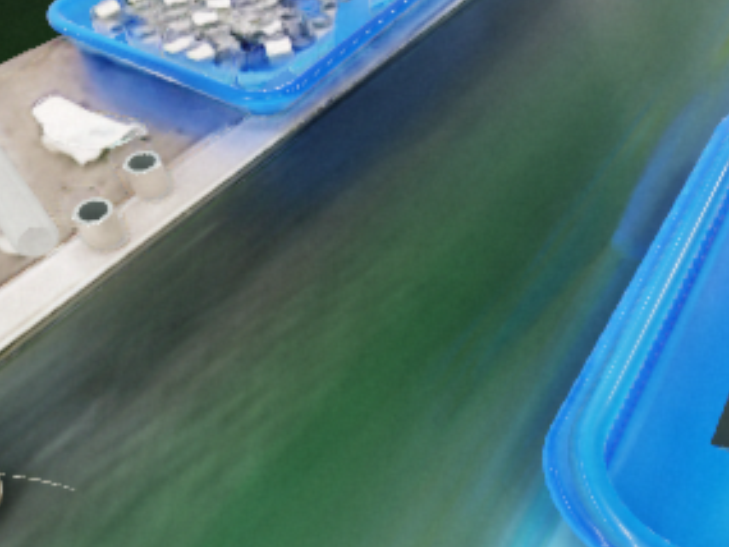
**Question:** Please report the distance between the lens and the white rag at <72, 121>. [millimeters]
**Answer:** I'd estimate 400 millimeters.

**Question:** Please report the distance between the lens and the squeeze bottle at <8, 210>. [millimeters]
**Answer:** I'd estimate 305 millimeters.

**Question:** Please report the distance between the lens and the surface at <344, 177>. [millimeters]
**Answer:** I'd estimate 399 millimeters.

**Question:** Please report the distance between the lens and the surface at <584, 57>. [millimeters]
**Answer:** I'd estimate 538 millimeters.

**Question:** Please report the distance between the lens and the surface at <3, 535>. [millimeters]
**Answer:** I'd estimate 208 millimeters.

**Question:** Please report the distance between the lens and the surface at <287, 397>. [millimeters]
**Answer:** I'd estimate 269 millimeters.

